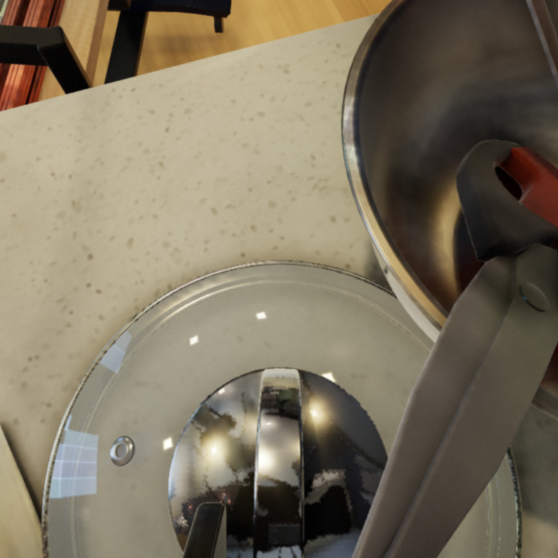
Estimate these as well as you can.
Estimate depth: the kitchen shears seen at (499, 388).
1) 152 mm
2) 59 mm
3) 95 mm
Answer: 3
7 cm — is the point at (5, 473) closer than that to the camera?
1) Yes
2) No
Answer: 2
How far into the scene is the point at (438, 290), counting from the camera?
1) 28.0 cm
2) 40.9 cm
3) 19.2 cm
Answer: 3
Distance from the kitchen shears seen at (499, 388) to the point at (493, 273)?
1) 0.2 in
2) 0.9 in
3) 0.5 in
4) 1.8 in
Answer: 4
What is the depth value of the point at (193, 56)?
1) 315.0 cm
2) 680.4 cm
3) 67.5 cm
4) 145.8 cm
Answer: 4
